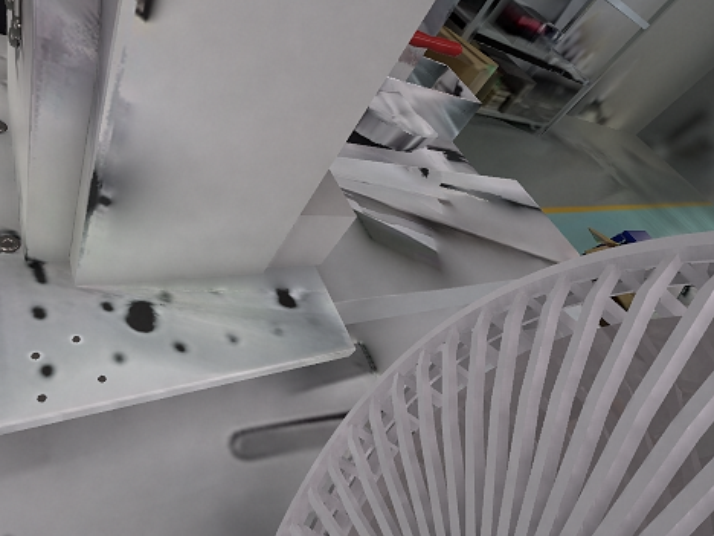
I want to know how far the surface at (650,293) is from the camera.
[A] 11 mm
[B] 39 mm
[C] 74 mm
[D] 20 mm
C
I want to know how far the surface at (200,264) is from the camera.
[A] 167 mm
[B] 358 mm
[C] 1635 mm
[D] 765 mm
A
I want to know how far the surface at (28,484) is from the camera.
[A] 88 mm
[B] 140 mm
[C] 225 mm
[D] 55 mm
B
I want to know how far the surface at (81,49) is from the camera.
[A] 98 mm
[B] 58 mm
A
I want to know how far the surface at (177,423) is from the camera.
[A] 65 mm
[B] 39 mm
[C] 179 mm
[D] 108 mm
C
